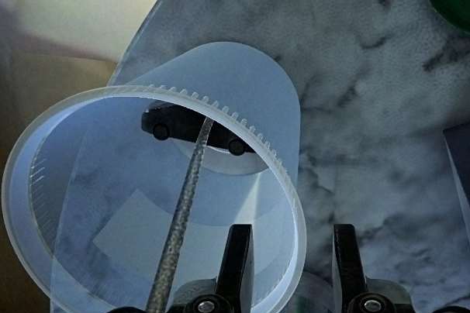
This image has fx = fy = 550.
Question: From the tips of the fingers, how far forward along the approach axis is pixel <179, 227>? No need to be exact.
Answer: 6 centimeters

Question: You're looking through the wrist camera. How would you move to aim straight at the teaspoon? No need to be exact.
Answer: 6 centimeters to the left and 4 centimeters down

Question: I'm teleoperating. How do I nudge the gripper in its own frame to get to pixel <195, 14>? No need to be exact.
Answer: 6 centimeters to the left, 5 centimeters up and 16 centimeters forward

Question: Depth to the teaspoon, please. No need to be exact.
Answer: 24 centimeters

Question: How far across, left or right, is pixel <179, 227> from the jaws? No need to be exact.
Answer: 5 centimeters to the left

